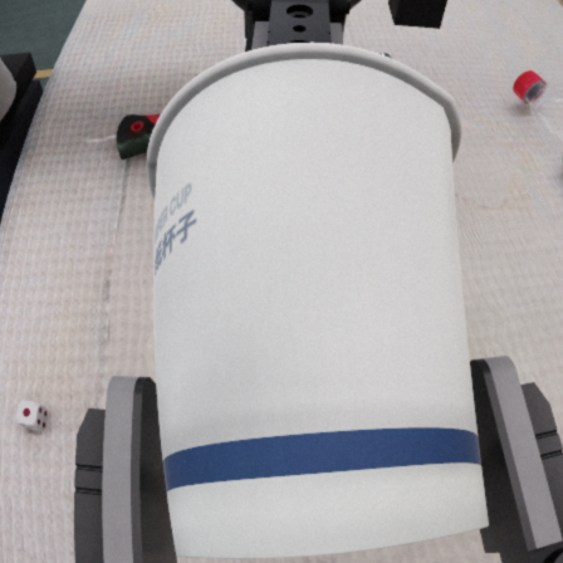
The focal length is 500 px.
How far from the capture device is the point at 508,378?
8.2 cm

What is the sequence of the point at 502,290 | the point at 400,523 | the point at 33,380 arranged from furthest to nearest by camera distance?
1. the point at 502,290
2. the point at 33,380
3. the point at 400,523

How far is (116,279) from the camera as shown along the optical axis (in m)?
0.36

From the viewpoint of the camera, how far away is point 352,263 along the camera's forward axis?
0.07m

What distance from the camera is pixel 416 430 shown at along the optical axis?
0.06 meters

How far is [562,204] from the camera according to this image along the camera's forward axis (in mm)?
390

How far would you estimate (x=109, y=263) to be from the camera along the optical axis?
1.205ft

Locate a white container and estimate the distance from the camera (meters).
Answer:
(272, 245), 0.073 meters

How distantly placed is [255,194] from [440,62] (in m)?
0.51

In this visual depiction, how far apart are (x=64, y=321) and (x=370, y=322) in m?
0.33

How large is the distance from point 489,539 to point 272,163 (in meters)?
0.08

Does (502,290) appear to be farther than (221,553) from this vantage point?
Yes

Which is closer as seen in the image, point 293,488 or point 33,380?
point 293,488

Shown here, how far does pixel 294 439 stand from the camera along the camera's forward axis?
0.202 feet

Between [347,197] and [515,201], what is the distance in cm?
37.3

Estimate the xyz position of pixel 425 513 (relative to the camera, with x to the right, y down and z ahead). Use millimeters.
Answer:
(17, 31, 59)

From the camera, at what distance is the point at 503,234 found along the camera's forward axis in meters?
0.37

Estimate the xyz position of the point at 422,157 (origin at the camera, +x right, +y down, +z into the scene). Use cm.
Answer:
(2.5, -2.3, 8.6)
